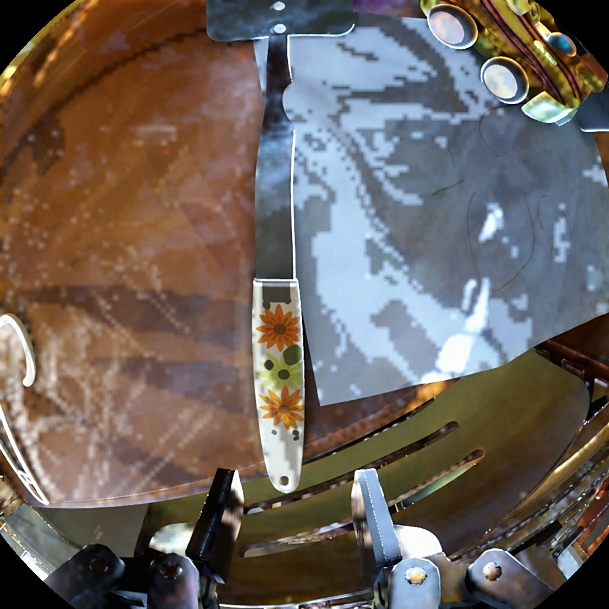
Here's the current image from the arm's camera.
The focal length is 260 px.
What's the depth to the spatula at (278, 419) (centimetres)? 11.4 centimetres
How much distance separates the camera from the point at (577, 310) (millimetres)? 115 millimetres
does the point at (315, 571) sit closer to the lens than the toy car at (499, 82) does No
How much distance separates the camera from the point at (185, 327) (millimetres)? 115 millimetres
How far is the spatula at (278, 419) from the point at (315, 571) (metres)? 0.143 metres
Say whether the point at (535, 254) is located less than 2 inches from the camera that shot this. No
